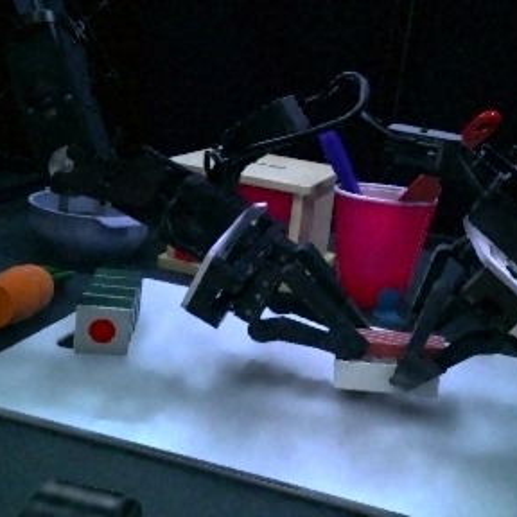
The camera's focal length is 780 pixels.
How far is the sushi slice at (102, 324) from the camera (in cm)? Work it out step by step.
True size ≈ 4.1 cm
Edge pixels: (100, 355), (105, 296)
Size in the image = √((105 − 100)² + (355 − 296)²) = 59 px
Depth = focal length × true size / size in the image = 780 × 4.1 / 59 = 54.2 cm
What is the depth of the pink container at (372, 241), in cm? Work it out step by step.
True size ≈ 7.8 cm
Edge pixels: (335, 238), (416, 260)
Size in the image = √((416 − 335)² + (260 − 238)²) = 84 px
Depth = focal length × true size / size in the image = 780 × 7.8 / 84 = 72.4 cm
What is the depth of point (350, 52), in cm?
99.4
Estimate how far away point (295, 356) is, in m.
0.599
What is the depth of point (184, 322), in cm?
63.5
